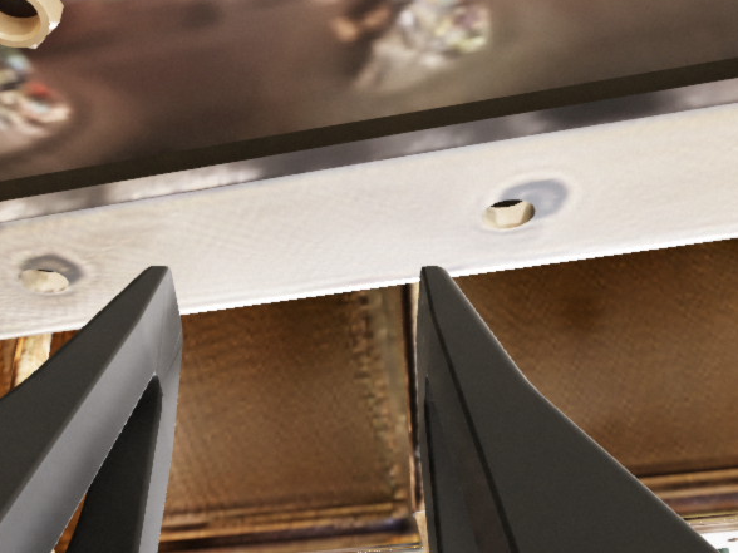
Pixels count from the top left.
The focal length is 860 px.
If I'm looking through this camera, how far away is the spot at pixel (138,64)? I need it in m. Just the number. 0.187
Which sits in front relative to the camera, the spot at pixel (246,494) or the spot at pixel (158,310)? spot at pixel (158,310)
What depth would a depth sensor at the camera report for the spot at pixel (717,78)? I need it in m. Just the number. 0.190
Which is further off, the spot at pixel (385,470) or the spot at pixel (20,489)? spot at pixel (385,470)
